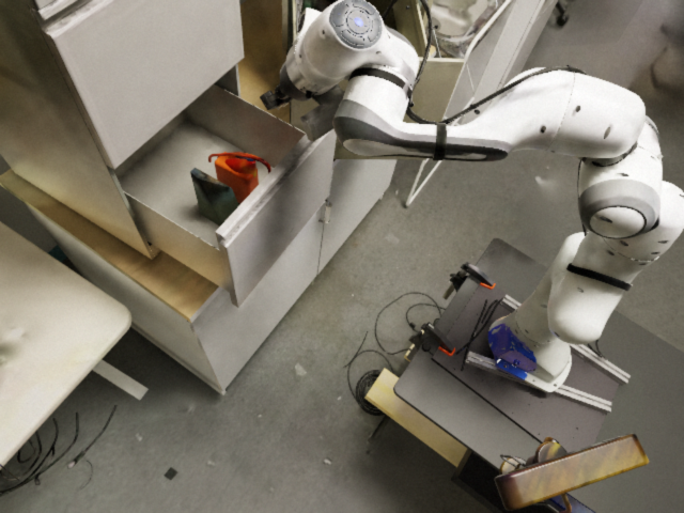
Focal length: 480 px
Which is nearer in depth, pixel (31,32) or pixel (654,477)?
Pixel (31,32).
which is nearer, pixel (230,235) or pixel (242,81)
Pixel (230,235).
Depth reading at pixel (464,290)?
4.6 feet.
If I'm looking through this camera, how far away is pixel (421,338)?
4.4 feet.
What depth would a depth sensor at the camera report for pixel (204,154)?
4.1 feet.
